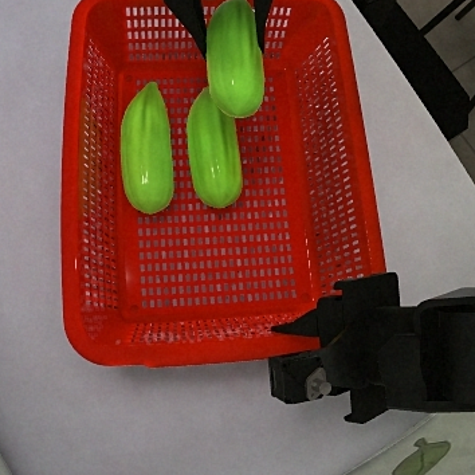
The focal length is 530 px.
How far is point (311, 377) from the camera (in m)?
0.284
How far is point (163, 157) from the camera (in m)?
0.495
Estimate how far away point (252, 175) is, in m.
0.551
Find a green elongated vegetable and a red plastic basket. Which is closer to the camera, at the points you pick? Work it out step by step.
Green elongated vegetable: at (153, 193), depth ≈ 48.0 cm
Red plastic basket: at (306, 24), depth ≈ 54.5 cm
Compare the depths: 48.0 < 54.5
Closer to the camera: green elongated vegetable
